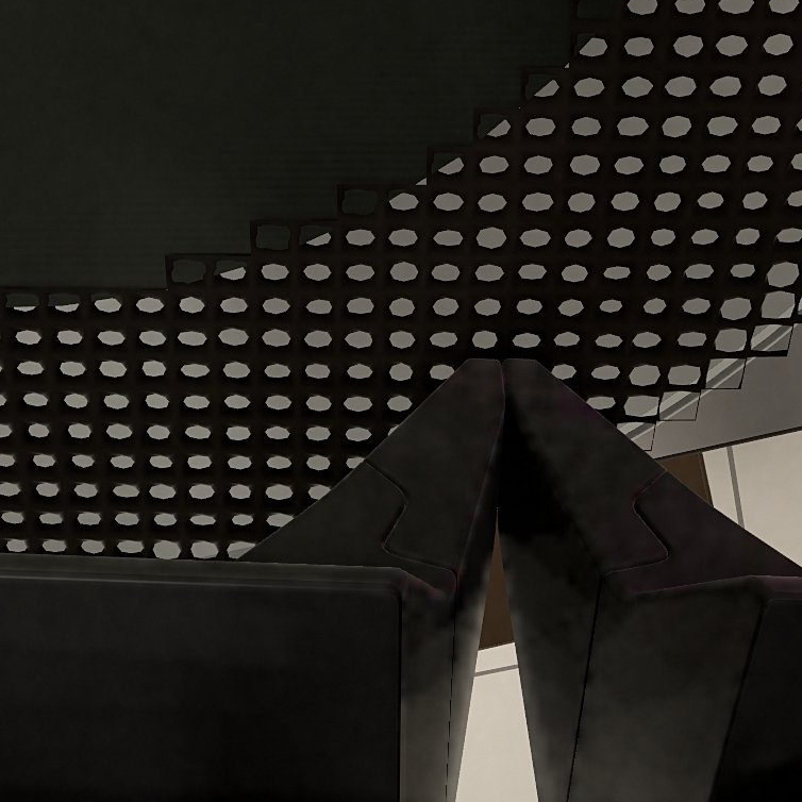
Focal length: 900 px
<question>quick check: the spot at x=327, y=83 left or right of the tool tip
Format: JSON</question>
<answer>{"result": "left"}</answer>
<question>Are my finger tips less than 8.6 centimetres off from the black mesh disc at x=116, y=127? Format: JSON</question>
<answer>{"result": true}</answer>
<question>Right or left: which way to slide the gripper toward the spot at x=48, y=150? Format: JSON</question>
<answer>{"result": "left"}</answer>
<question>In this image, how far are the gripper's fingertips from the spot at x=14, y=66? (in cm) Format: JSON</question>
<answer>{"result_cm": 6.6}</answer>
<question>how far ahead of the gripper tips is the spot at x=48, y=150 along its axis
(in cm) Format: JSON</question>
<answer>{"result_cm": 0.5}</answer>
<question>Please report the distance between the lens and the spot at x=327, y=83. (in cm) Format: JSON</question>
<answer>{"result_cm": 10.0}</answer>
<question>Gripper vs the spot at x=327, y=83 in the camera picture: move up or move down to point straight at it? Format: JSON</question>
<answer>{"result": "up"}</answer>
